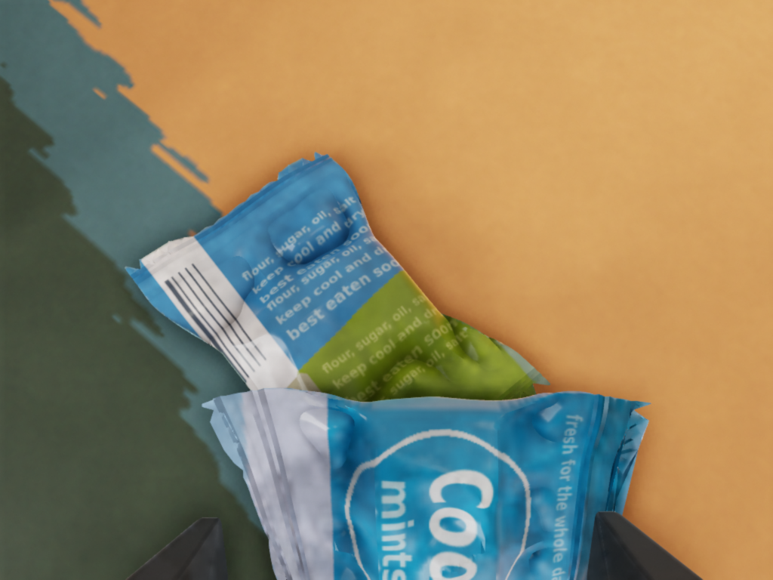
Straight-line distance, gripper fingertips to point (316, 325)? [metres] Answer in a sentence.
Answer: Distance from the claw tips to point (316, 325) is estimated at 0.037 m.
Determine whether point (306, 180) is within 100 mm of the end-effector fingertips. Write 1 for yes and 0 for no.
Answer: 1
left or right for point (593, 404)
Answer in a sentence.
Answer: To bring the tool in line with point (593, 404), nudge it right.
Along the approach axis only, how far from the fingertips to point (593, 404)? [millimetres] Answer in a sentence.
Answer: The gripper's remaining advance to be level with point (593, 404) is 5 mm.
